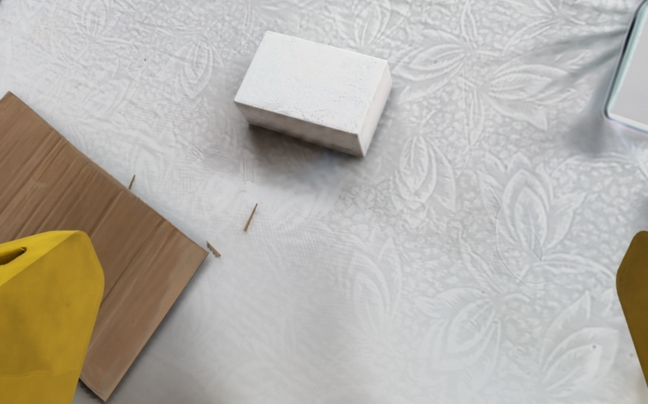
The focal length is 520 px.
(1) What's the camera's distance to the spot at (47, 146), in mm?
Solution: approx. 437 mm
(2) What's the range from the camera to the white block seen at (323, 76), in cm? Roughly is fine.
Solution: approx. 36 cm
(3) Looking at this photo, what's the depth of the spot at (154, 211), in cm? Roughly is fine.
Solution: approx. 39 cm
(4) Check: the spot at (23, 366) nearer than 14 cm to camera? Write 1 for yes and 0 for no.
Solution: 1
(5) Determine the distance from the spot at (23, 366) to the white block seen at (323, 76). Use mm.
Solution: approx. 312 mm
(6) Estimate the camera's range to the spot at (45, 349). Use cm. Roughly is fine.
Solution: approx. 8 cm
